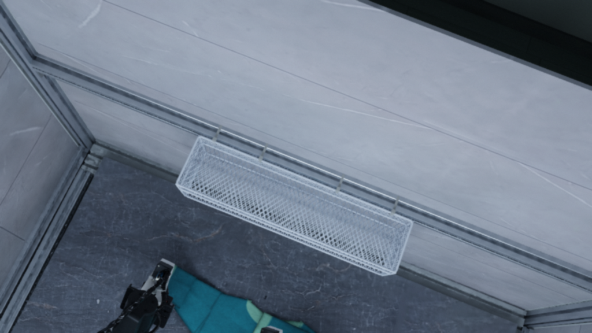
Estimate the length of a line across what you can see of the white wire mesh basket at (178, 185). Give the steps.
Physical size ≈ 43.7 cm
Edges: (188, 154), (406, 242)
Size in the image = √((406 - 188)² + (242 - 154)²) = 235 px
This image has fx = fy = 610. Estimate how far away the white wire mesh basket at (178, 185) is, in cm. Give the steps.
Depth = focal length × physical size / size in the image = 610 × 43.7 / 235 = 113.4 cm
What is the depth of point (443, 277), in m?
1.505
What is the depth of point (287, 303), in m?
1.435
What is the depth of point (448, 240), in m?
1.227
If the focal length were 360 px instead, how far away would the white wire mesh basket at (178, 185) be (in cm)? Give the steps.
Depth = focal length × physical size / size in the image = 360 × 43.7 / 235 = 66.9 cm
